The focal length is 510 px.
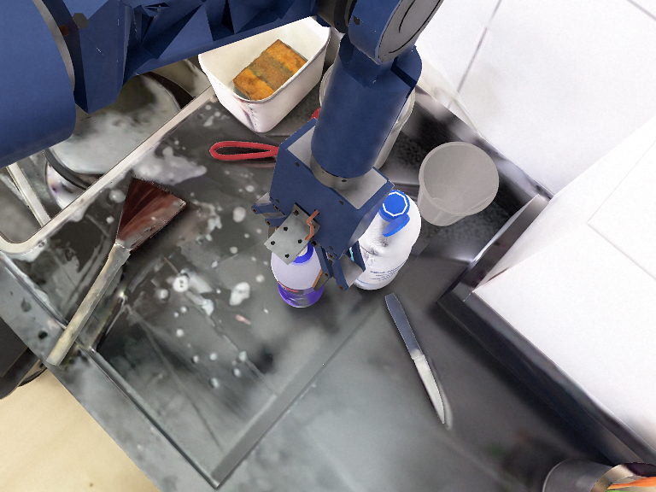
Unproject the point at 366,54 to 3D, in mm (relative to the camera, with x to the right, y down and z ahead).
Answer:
(19, -95, 254)

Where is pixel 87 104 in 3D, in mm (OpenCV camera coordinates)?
(-79, -46, 168)

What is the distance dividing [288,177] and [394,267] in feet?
0.826

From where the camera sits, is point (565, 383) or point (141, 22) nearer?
point (141, 22)

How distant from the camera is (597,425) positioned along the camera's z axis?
0.599m

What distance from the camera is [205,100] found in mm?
798

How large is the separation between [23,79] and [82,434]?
63.12 inches

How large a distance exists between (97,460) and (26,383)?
0.298 metres

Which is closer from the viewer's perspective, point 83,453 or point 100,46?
point 100,46

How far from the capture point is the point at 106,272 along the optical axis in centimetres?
69.3

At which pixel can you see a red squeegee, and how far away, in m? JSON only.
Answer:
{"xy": [227, 143], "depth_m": 0.770}

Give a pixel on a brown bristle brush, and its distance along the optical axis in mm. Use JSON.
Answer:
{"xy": [137, 219], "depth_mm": 716}

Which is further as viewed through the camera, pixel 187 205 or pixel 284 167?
pixel 187 205

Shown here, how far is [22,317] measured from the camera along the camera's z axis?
0.688 meters

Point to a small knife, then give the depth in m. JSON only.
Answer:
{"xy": [411, 345], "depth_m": 0.682}

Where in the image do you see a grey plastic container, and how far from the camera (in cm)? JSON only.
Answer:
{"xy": [452, 181], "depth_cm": 73.1}

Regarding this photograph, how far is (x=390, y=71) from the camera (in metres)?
0.281

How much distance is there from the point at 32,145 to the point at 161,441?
0.590 m

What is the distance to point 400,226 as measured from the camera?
1.516 feet

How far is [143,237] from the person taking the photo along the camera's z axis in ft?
2.339

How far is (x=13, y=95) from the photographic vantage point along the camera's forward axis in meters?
0.130
